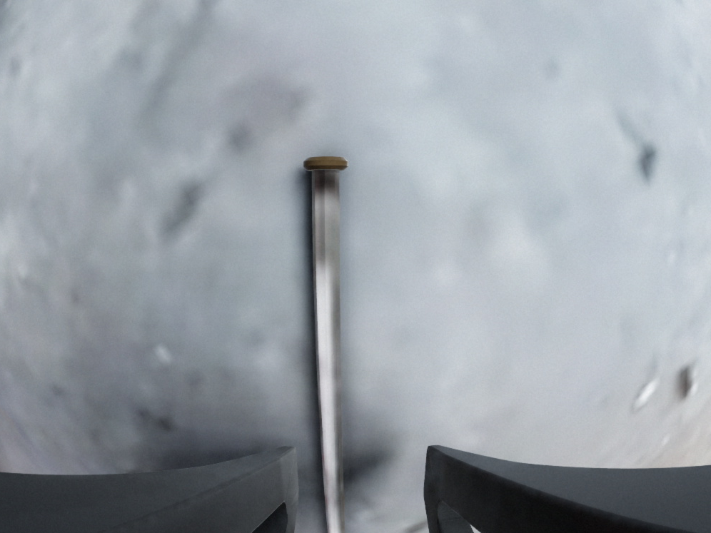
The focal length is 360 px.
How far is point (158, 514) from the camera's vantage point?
0.069ft

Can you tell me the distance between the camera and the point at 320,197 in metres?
0.067

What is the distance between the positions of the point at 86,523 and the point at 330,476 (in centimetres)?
7.8

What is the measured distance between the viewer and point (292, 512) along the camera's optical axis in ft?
0.206

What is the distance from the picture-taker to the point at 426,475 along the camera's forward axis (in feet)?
0.233

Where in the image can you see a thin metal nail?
(328, 388)

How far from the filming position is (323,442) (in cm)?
8.0

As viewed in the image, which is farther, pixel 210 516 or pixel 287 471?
pixel 287 471

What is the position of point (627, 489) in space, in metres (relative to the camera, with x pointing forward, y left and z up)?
(0.021, -0.024, -0.019)

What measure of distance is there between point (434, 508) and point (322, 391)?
0.116 feet

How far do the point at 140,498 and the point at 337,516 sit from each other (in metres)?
0.083

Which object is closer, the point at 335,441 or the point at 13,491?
the point at 13,491

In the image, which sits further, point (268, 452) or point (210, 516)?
point (268, 452)

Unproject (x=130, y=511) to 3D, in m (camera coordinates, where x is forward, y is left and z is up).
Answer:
(0.020, 0.017, -0.019)

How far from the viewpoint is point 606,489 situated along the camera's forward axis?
0.023 m

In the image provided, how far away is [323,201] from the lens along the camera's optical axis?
0.221ft

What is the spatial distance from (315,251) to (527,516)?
57 mm

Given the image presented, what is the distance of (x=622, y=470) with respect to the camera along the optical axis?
0.087 feet
